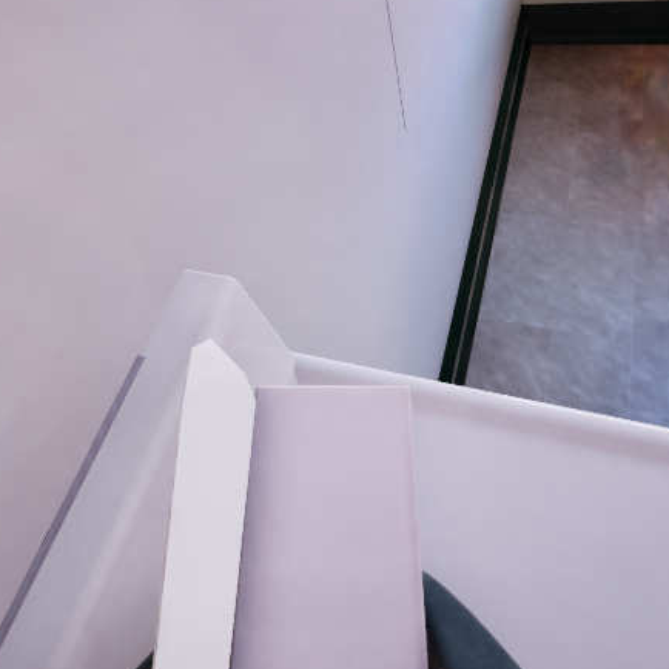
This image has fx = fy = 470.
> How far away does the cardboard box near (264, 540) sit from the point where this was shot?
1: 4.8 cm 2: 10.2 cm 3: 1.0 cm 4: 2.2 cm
2
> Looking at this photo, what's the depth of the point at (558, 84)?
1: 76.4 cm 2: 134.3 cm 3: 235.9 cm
2
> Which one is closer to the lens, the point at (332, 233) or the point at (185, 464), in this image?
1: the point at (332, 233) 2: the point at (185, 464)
2
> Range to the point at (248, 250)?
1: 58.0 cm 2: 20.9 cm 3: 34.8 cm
2
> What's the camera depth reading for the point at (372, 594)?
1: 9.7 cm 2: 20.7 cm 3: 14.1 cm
1
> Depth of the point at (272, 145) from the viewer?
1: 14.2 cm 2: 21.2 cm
2
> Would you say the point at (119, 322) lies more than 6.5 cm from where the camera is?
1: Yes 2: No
1
